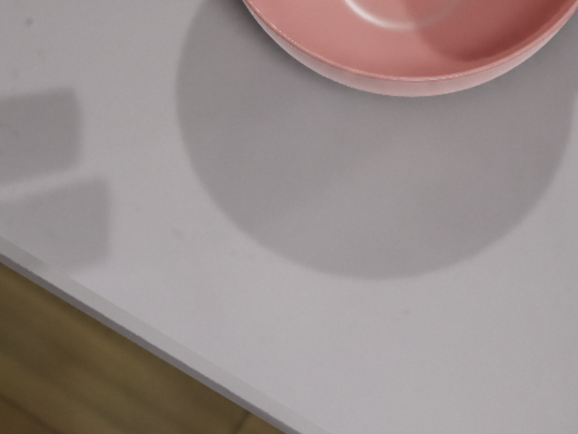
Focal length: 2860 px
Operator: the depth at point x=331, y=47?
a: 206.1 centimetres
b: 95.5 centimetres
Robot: b
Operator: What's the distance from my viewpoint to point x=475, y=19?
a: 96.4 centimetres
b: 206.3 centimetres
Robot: a
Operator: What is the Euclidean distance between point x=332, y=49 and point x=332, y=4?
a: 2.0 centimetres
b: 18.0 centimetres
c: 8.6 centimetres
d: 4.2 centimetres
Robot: a
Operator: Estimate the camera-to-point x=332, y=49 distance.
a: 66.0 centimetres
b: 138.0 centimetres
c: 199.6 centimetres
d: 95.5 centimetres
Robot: d
